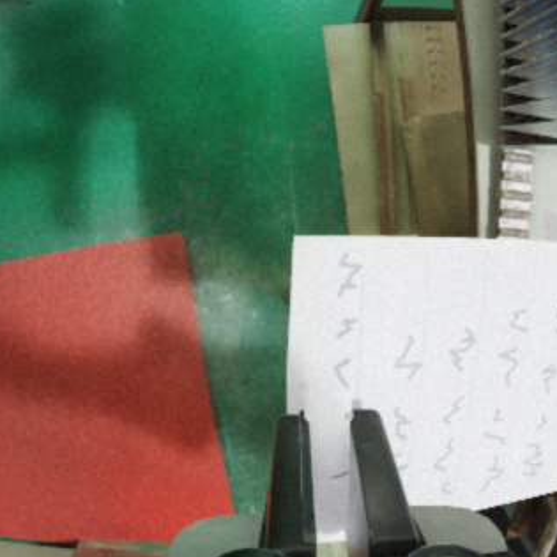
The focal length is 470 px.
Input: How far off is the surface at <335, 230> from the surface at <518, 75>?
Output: 85.2 centimeters.
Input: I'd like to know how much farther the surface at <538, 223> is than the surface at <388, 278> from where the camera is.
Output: 23.7 centimeters.
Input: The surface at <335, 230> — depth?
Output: 113.6 centimeters.
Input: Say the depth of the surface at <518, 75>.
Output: 28.6 centimeters.
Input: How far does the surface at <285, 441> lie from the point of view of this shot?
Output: 7.2 centimeters.
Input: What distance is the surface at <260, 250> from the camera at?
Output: 115.4 centimeters.
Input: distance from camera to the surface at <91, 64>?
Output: 106.4 centimeters.
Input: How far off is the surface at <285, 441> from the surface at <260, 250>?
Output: 108.7 centimeters.
